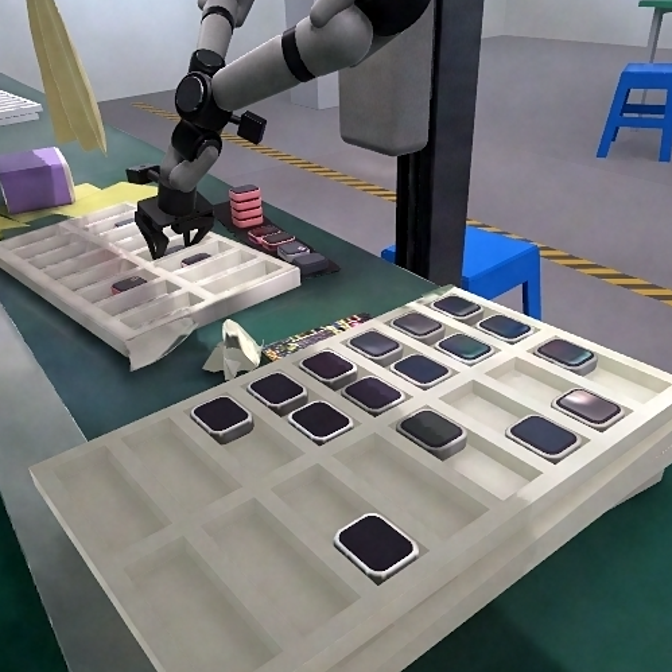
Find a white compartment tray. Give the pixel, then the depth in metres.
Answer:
(78, 265), 1.092 metres

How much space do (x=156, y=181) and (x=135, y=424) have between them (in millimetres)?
592

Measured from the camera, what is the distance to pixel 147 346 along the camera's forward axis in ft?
2.72

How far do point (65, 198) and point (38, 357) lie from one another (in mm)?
644

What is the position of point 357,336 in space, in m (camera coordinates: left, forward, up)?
(-0.021, 0.672, -0.002)

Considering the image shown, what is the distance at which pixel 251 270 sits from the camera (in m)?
1.03

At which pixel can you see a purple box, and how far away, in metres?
(26, 185), 1.357 metres

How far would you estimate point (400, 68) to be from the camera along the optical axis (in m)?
1.15

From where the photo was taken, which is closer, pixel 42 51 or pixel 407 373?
pixel 407 373

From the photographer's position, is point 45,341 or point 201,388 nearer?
point 201,388

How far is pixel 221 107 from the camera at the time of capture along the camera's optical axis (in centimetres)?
93.5

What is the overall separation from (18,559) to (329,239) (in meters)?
0.77

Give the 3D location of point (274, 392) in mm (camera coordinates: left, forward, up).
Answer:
(55, 587, -51)

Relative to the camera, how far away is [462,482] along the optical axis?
48.0 centimetres

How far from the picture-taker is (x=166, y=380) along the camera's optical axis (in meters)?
0.80

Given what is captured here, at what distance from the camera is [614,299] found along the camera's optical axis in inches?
102.44

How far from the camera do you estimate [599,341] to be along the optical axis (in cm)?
233.5

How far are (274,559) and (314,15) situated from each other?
64.8 cm

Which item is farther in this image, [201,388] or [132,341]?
[132,341]
